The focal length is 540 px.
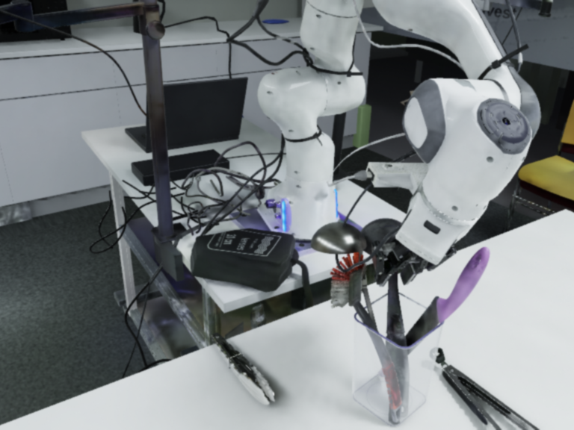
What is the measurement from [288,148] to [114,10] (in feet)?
1.451

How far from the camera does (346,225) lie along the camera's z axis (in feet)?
2.778

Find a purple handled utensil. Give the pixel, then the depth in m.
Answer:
(467, 284), 0.742 m

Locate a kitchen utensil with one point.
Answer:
(343, 290)

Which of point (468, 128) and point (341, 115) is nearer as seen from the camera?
point (468, 128)

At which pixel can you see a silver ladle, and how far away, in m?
(333, 239), 0.823 m

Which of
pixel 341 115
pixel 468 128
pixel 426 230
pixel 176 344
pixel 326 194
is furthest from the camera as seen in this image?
pixel 176 344

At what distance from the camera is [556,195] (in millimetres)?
2341

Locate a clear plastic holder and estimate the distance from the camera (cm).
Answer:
(381, 381), 80.5 cm

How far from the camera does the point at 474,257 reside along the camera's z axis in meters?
0.733

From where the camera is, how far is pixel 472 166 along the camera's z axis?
596mm

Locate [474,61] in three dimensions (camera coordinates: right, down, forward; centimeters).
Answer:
(26.4, -21.6, 74.9)

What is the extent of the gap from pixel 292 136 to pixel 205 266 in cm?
33.5

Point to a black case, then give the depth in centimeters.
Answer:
[216,255], 112.9 centimeters

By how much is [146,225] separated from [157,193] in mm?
781

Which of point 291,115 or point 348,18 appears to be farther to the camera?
point 291,115

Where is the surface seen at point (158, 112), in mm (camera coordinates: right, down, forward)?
(-273, -219, 1168)

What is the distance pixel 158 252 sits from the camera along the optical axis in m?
1.366

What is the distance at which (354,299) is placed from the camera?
81.4 cm

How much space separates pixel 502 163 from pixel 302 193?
0.685 m

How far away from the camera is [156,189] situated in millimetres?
1255

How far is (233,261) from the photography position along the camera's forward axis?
1.117 meters
